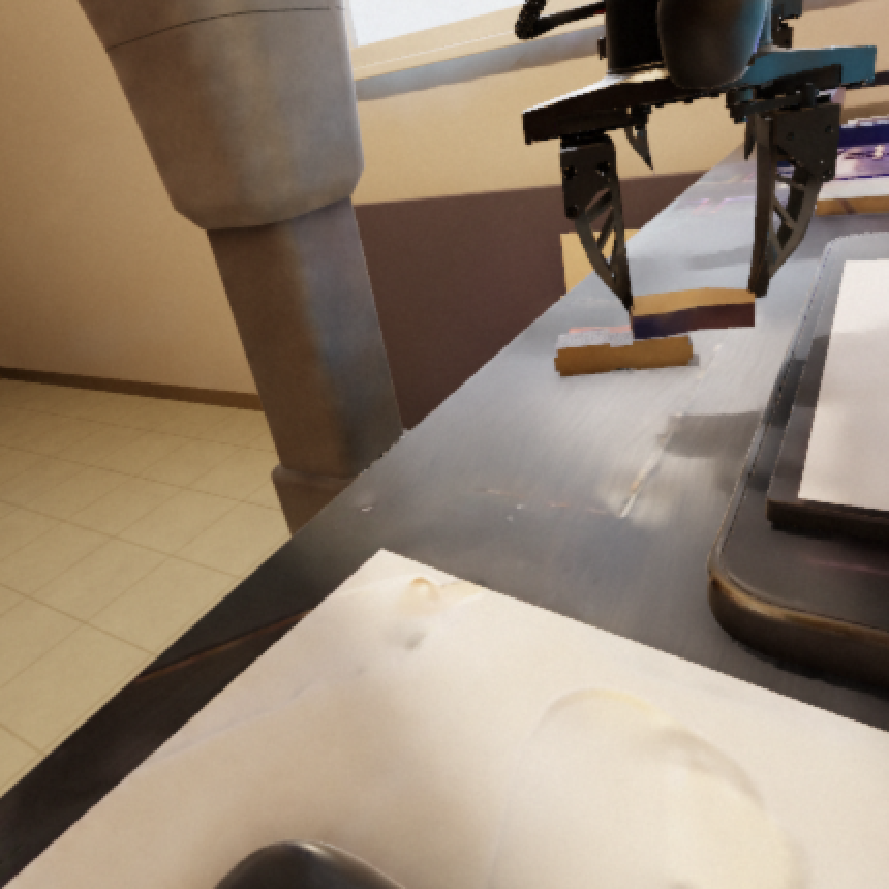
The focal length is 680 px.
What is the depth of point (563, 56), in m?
1.392
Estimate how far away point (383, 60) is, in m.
1.567
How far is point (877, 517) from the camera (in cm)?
23.9
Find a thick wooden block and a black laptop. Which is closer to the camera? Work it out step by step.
Thick wooden block: pixel (670, 311), depth ≈ 34.1 cm
Black laptop: pixel (875, 249), depth ≈ 48.4 cm
Depths: 34.1 < 48.4
Closer to the camera: thick wooden block
